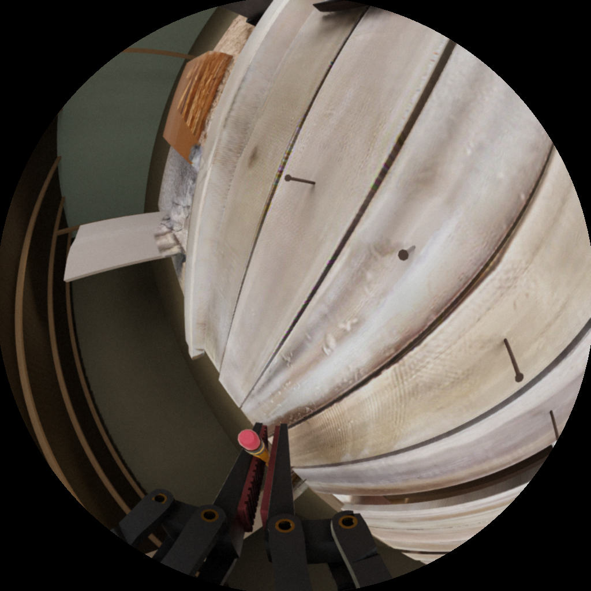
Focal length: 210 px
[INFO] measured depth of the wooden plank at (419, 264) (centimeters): 9.1
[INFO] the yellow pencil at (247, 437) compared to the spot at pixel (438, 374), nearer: yellow pencil at (247, 437)
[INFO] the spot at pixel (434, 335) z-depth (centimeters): 9.1
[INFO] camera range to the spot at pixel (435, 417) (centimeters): 9.5
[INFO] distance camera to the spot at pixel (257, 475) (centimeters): 6.9
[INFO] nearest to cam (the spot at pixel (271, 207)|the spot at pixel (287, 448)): spot at pixel (287, 448)
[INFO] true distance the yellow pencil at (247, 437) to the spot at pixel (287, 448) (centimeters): 4.3
